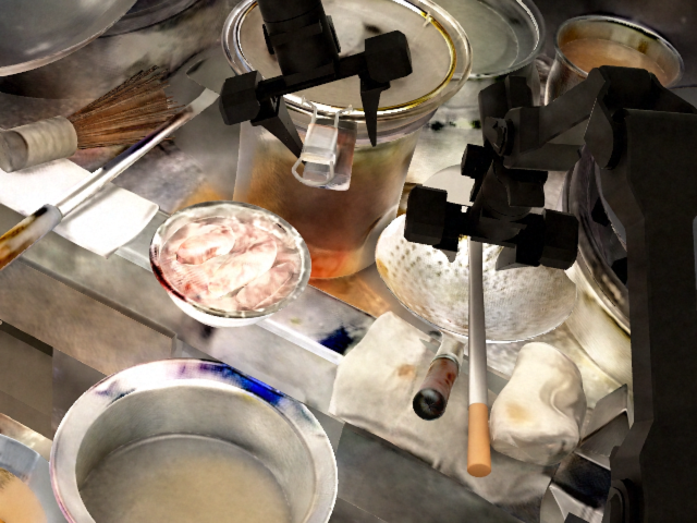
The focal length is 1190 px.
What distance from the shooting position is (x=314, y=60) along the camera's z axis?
1.111 m

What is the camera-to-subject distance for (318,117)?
1203 mm

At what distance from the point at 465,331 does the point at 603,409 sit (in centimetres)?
22.4

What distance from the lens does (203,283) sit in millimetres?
1217

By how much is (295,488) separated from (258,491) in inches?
1.86

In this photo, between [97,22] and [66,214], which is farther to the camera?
[97,22]

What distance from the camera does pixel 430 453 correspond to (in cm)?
121.4

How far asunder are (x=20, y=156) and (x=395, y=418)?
1.668 feet

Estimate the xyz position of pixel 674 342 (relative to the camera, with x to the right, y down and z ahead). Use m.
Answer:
(0.233, 0.058, 0.854)

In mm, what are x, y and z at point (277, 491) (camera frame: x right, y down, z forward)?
(-79, 256, 1328)

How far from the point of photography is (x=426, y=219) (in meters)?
1.267

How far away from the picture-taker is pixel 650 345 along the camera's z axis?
0.851 m

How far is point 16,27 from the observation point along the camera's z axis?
4.820 feet

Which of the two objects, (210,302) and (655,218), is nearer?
(655,218)

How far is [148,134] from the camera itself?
1.419 meters

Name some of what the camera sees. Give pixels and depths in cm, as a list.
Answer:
- wok brush (100, 118): 141.6 cm
- white cloth towel (527, 412): 115.1 cm
- steel ladle (480, 414): 117.7 cm

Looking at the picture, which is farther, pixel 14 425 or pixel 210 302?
pixel 14 425

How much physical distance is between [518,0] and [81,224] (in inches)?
28.00
